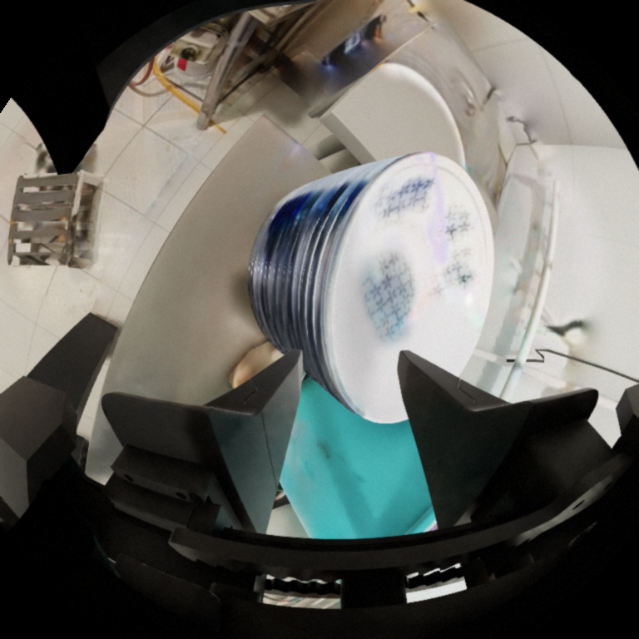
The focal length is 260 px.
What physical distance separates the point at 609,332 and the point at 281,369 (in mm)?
628

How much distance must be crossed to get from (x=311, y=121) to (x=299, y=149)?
101.0 centimetres

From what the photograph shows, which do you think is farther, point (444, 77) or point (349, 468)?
point (444, 77)

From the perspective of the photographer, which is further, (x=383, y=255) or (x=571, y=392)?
(x=383, y=255)

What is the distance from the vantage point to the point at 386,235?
0.749ft

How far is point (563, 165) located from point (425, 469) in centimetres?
96.6

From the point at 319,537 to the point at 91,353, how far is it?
75.1 cm

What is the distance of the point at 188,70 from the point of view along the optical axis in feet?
1.970

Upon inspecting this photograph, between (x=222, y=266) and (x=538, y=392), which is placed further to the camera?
(x=538, y=392)

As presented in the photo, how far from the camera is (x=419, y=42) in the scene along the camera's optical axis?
0.975 feet

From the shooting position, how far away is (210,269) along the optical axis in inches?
11.91

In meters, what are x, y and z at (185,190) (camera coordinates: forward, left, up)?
(0.846, 0.526, 0.506)

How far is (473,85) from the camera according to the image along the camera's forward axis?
414 mm

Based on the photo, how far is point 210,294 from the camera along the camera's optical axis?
0.310 metres

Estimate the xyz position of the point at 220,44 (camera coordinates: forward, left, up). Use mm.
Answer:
(562, 387, 1078)

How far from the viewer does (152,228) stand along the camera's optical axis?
821 millimetres

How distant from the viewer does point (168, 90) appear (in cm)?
65.2
